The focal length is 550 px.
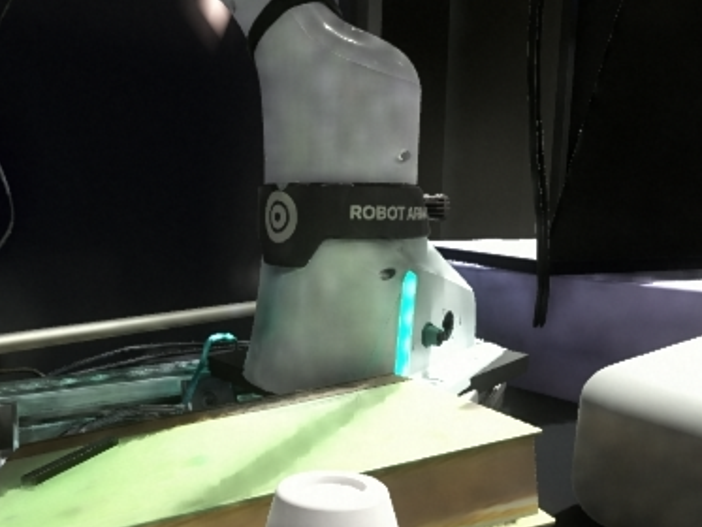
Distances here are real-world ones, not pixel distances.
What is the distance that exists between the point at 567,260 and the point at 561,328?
0.212 ft

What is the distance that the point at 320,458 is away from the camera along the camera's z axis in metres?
0.207

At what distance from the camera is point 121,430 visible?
0.914ft

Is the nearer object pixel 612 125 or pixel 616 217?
pixel 612 125

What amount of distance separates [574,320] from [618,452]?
24.5 centimetres

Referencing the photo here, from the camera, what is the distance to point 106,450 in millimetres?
244

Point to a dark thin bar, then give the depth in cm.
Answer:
[110,443], 24.7 cm

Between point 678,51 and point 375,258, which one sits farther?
point 678,51

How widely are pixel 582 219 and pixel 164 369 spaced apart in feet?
1.282

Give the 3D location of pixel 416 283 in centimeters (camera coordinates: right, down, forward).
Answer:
(4.2, 1.4, 37.4)

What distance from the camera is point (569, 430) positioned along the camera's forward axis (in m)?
0.479

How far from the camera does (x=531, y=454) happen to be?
0.710ft

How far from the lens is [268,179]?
38.3 cm

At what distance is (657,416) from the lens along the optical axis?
294mm

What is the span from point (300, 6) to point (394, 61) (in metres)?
0.068

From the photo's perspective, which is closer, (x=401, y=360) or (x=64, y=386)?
(x=401, y=360)

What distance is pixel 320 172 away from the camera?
1.160 ft

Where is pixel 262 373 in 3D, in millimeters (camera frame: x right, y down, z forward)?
(-62, 76, 374)
